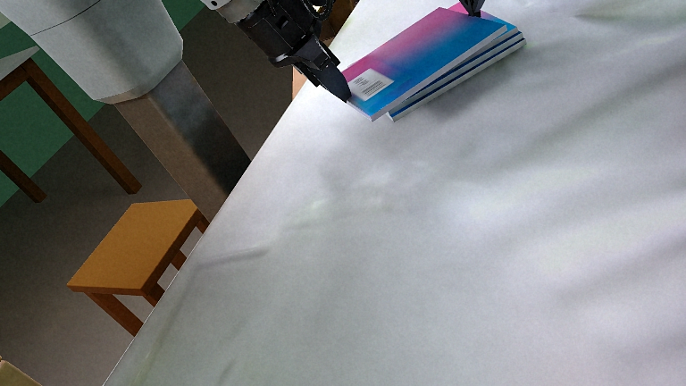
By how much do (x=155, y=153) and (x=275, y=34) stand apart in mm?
448

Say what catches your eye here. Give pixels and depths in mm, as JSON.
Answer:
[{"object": "pink blue jotter", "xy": [401, 57], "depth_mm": 687}, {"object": "stool", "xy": [146, 238], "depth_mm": 1420}]

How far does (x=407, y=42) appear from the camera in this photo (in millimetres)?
711

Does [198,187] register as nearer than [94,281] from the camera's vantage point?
Yes

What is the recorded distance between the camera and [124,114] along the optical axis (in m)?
0.882

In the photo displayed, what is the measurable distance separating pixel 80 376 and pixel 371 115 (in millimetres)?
1754

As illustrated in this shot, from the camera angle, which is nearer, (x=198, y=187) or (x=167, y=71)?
(x=167, y=71)

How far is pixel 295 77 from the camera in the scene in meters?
1.320

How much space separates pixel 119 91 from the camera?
80.3cm

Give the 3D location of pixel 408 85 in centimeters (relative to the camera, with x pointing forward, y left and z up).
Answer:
(62.8, -7.6, 12.4)

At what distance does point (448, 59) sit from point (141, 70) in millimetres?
446

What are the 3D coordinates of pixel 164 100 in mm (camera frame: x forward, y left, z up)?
(846, 276, 143)

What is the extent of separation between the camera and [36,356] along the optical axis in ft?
6.899

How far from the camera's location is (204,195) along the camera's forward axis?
97.0 cm

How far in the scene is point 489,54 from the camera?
0.685 m

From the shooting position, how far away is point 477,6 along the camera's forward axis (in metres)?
0.679

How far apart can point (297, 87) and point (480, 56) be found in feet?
2.259

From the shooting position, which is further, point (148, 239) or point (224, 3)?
point (148, 239)
